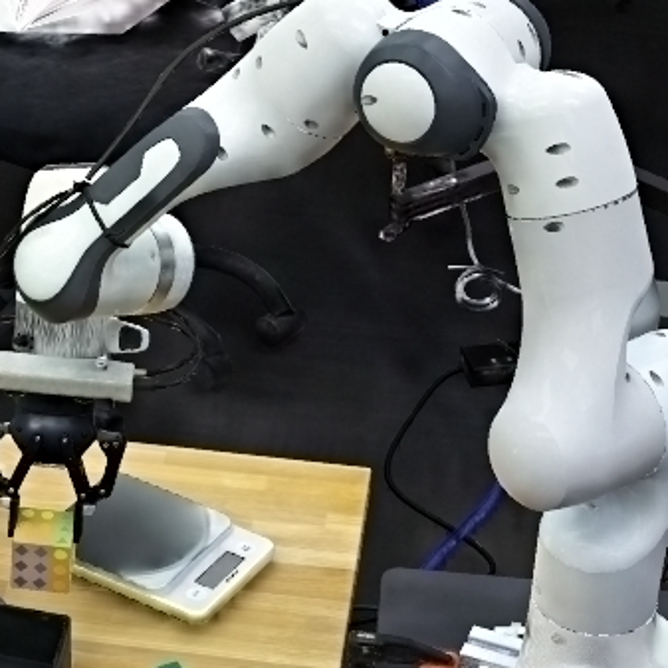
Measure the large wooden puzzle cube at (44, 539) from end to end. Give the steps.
Physical span ≈ 7.7 cm
Edges: (39, 590), (48, 509)
Span in pixels = √((48 - 39)² + (590 - 509)²) = 81 px
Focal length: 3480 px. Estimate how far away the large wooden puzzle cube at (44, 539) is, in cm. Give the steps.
Depth = focal length × physical span / span in pixels = 3480 × 7.7 / 81 = 330.8 cm
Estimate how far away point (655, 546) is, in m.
2.985
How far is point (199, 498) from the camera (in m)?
3.597
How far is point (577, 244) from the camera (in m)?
2.866
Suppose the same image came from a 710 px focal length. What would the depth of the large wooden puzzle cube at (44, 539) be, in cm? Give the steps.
Depth = focal length × physical span / span in pixels = 710 × 7.7 / 81 = 67.5 cm
